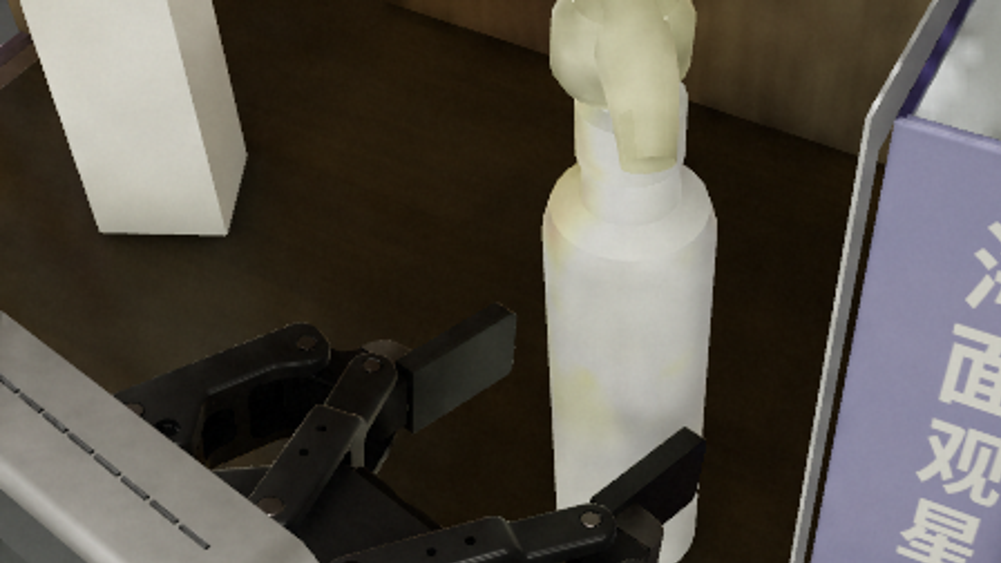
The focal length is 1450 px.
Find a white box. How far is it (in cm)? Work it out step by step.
Position in the image: (179, 175)
Endpoints: (65, 130), (231, 92)
Size in pixels = sqrt((231 - 65)**2 + (130 - 92)**2) = 170 px
Real size ~ 6.2 cm
Depth = focal length * real size / size in pixels = 1450 * 6.2 / 170 = 52.9 cm
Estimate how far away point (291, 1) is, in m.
0.62
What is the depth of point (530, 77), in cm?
58.0
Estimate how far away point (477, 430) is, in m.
0.47
